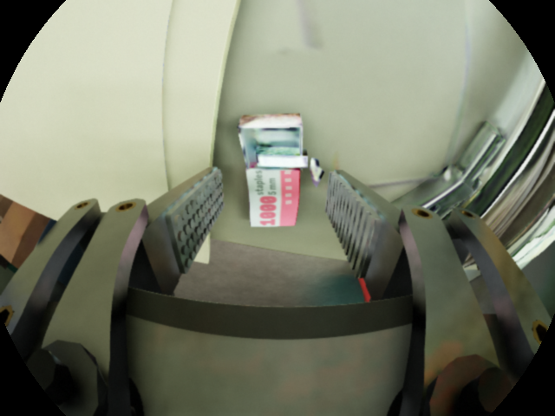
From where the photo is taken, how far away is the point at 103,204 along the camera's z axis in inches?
5.32

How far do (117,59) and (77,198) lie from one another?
0.492 ft

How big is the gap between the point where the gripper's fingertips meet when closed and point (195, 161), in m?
0.049

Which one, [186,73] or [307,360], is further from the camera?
[186,73]

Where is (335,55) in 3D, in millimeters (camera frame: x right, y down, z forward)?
(27, -71, 74)

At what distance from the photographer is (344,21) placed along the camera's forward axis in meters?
0.060

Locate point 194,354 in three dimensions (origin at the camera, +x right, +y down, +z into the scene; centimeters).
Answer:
(-0.9, 1.6, 1.7)

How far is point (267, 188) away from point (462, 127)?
14.2cm

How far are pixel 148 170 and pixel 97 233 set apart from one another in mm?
99

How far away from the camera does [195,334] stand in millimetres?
19

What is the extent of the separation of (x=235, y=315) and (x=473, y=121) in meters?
0.170

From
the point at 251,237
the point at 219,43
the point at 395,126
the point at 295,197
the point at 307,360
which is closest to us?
the point at 307,360

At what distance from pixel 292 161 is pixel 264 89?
0.040 metres

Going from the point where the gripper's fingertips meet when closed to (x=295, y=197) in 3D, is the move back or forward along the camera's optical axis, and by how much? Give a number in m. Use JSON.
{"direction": "forward", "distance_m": 0.024}

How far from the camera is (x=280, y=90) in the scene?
8.9 cm

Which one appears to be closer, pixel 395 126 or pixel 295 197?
pixel 395 126

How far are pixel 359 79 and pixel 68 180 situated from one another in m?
0.233

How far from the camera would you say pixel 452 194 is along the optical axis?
0.113m

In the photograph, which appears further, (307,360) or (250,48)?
(250,48)

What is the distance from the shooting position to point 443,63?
65 millimetres

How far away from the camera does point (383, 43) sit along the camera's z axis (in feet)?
0.215

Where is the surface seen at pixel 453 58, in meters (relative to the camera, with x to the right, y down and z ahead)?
(0.097, -0.082, 0.060)

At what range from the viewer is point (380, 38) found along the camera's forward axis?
0.064m

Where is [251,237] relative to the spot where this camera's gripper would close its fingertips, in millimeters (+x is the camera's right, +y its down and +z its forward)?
(-23, 36, 78)

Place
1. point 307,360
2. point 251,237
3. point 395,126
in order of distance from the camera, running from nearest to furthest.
point 307,360
point 395,126
point 251,237

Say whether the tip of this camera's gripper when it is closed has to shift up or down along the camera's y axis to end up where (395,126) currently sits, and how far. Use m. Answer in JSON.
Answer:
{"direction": "up", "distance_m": 0.037}

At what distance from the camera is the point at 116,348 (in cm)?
1.3
